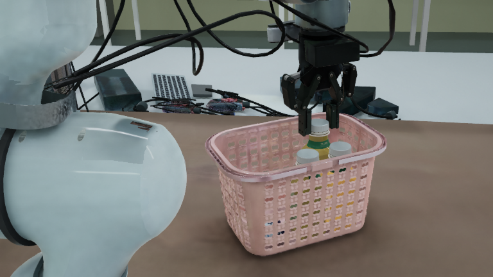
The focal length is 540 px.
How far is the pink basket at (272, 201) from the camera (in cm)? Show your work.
Physical span ≈ 27.0 cm
Edge pixels: (223, 199), (374, 158)
Span in pixels = √((374 − 223)² + (199 − 158)²) = 156 px
Distance from the camera = focal length × physical span ÷ span in pixels = 540 × 27.0 ÷ 156 = 93.5 cm
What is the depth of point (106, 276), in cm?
45.9
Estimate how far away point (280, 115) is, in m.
1.495
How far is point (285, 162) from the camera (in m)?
1.064
